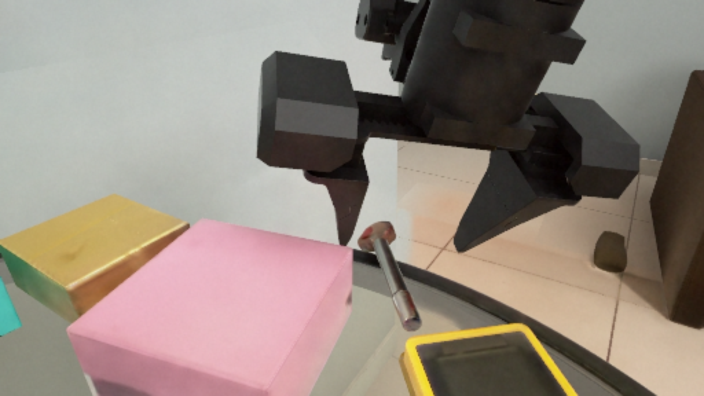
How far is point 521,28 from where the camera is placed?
0.17 m

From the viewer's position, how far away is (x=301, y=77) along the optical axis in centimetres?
20.0

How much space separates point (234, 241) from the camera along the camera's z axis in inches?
10.25

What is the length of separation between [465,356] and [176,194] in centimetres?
42.3

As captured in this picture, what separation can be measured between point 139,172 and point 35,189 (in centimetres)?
10.3

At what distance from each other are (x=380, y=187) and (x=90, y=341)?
0.84 m

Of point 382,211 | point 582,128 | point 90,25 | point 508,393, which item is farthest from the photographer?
point 382,211

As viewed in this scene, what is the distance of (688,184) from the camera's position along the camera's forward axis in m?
1.50

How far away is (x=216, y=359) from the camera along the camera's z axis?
0.602 feet

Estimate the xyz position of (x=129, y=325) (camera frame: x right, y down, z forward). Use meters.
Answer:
(-0.096, 0.055, 0.201)

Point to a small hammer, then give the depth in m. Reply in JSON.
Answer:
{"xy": [377, 237], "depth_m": 0.326}

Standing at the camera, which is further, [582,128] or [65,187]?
[65,187]

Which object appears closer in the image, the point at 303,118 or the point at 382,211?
the point at 303,118

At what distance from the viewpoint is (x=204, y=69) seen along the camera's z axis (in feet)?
1.78

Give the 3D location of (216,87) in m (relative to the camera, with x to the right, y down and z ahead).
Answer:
(-0.164, -0.134, 0.564)

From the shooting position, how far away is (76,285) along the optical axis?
251mm

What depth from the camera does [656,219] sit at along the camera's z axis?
183.9cm

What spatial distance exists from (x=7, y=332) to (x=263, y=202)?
0.43m
